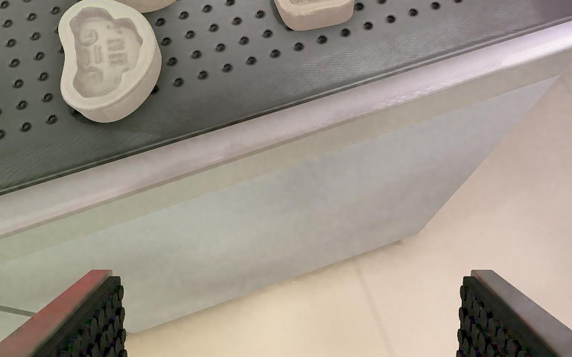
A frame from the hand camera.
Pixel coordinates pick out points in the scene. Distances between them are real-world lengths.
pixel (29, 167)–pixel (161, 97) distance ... 7.2cm
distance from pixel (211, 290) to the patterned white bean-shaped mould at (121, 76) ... 59.0cm
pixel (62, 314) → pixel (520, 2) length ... 27.5cm
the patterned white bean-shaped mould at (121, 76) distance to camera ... 25.0cm
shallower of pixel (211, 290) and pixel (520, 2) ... Pixel (520, 2)
